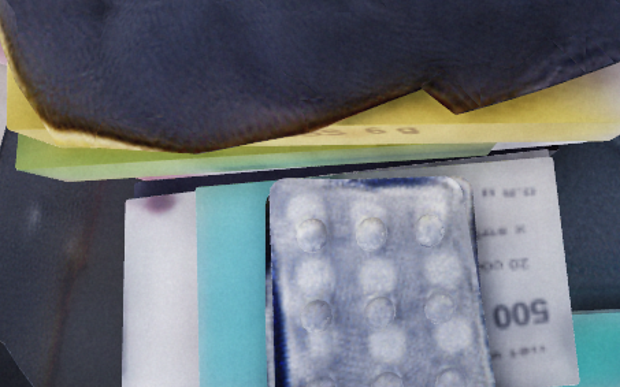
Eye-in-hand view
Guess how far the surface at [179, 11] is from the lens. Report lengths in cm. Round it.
12 centimetres
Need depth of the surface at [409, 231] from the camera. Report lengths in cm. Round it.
16 centimetres
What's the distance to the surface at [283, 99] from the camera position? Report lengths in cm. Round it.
13 centimetres
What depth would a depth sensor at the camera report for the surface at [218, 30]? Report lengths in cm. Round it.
12 centimetres
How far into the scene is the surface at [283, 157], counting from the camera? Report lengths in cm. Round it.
17 centimetres
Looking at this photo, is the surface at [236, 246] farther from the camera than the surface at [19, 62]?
yes
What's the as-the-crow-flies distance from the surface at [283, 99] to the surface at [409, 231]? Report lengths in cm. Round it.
6 centimetres
